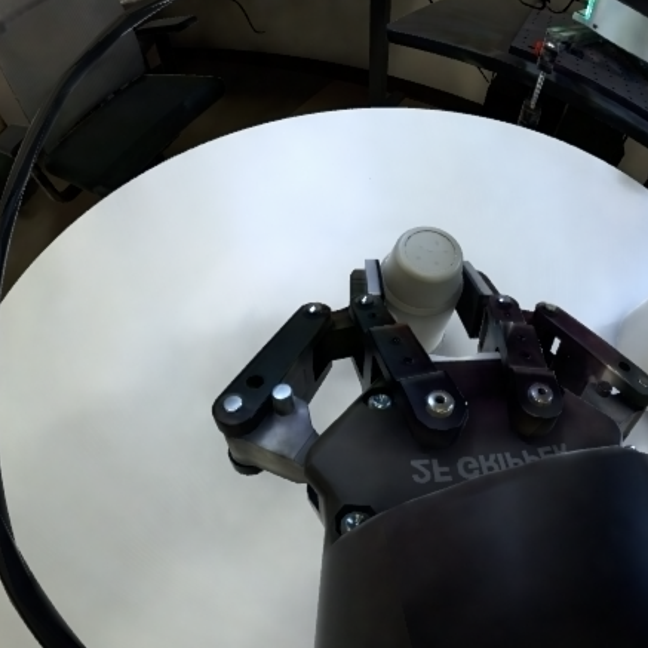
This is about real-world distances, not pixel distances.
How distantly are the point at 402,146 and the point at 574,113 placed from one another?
298 mm

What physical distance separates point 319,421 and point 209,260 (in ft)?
0.427

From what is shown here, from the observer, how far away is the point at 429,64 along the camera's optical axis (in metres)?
1.231

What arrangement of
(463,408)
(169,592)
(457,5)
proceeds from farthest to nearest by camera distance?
(457,5), (169,592), (463,408)

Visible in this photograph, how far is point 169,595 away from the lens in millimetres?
141

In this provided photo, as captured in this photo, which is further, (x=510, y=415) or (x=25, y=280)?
(x=25, y=280)

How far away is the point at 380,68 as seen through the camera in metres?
1.088

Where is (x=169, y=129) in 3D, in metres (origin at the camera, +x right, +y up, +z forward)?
(-0.398, 0.480, 0.715)

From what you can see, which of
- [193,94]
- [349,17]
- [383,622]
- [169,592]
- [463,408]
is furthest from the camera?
[349,17]

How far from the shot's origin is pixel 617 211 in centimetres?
22.2

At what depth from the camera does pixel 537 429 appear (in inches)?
2.62

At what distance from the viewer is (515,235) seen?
21.8 centimetres

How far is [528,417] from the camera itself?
2.62 inches

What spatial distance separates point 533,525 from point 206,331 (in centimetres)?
19.9

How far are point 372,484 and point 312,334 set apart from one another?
0.053 m

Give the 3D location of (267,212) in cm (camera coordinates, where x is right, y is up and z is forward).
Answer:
(-4.1, 8.0, 23.9)

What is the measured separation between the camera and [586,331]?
3.86 inches

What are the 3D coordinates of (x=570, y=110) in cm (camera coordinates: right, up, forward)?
(33.0, 27.2, 31.0)

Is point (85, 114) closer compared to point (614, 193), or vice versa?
point (614, 193)

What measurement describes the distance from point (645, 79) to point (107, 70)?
133.9 cm

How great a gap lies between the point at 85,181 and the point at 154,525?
82.1 centimetres

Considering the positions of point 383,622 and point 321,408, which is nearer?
point 383,622

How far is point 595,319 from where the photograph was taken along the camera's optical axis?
0.187 m
